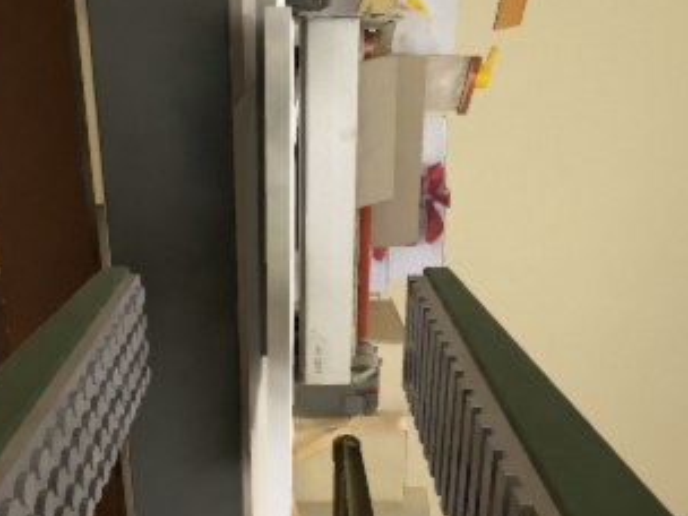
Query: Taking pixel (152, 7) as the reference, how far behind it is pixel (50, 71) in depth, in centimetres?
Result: 48.2 centimetres
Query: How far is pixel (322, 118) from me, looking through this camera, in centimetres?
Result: 60.6 centimetres
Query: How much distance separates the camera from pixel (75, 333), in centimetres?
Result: 9.0 centimetres
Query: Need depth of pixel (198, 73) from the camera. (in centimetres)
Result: 14.2 centimetres
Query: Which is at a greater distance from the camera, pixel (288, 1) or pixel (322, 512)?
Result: pixel (322, 512)
